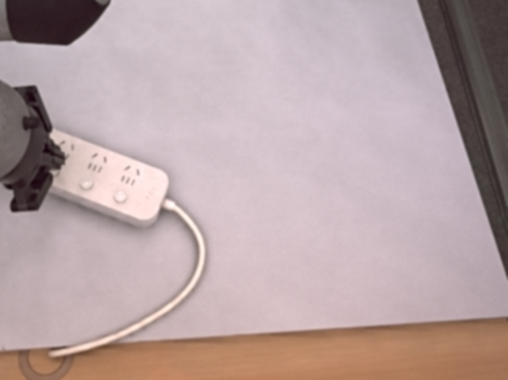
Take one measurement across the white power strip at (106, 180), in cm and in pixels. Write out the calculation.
Physical size ≈ 7.2 cm
Edges: (96, 210), (117, 153)
Size in the image = √((117 − 96)² + (210 − 153)²) = 61 px
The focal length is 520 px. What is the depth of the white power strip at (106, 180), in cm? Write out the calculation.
Depth = focal length × physical size ÷ size in the image = 520 × 7.2 ÷ 61 = 61.4 cm
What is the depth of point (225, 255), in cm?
62.6
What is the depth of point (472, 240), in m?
0.673
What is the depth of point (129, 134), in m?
0.675
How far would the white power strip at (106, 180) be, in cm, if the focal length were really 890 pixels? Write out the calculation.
Depth = focal length × physical size ÷ size in the image = 890 × 7.2 ÷ 61 = 105.0 cm
